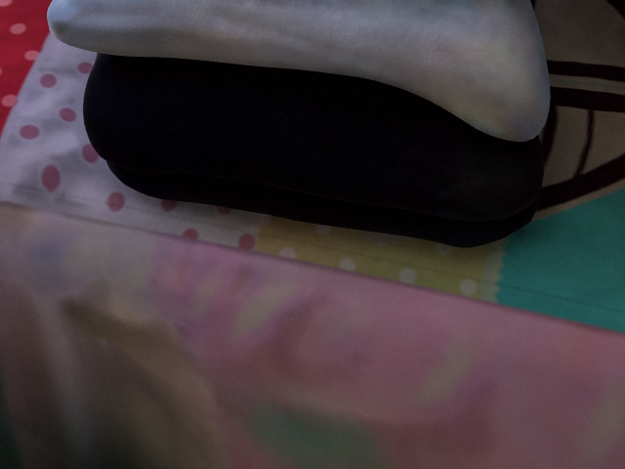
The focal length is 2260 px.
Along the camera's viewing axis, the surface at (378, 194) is 846 mm out.
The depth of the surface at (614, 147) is 916 mm.
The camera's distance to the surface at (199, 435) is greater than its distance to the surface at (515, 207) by 160 mm.
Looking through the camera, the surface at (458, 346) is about 906 mm away.
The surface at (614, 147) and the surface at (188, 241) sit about 177 mm from each other.
